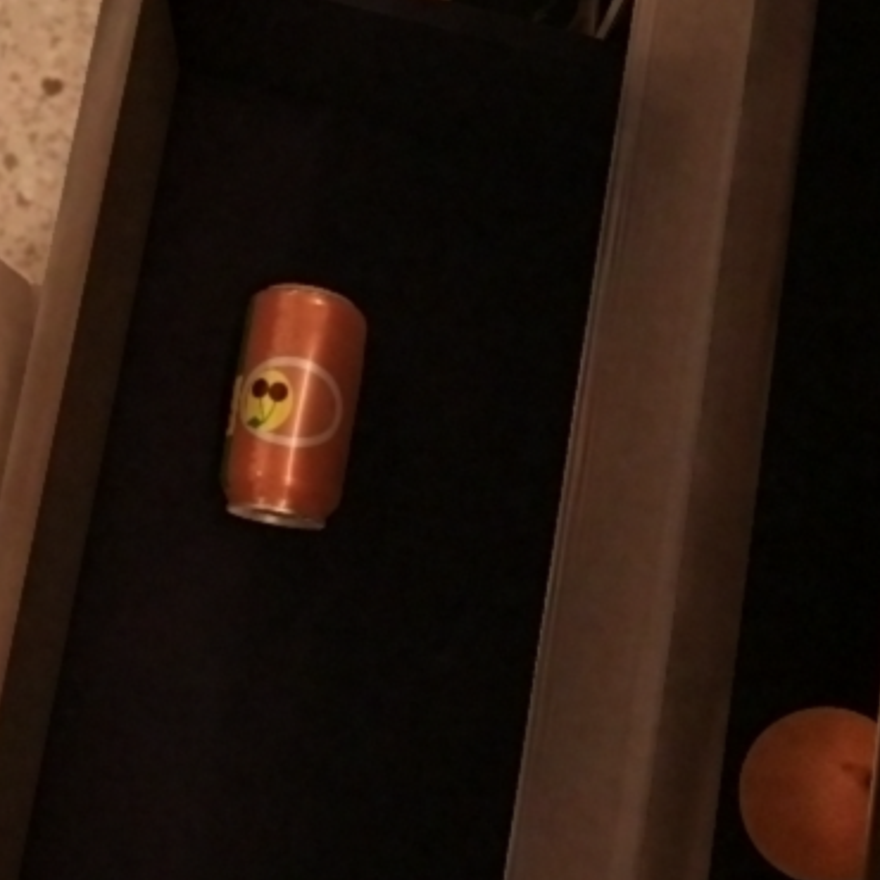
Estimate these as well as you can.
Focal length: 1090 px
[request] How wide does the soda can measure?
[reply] 0.064m
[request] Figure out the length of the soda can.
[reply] 0.134m
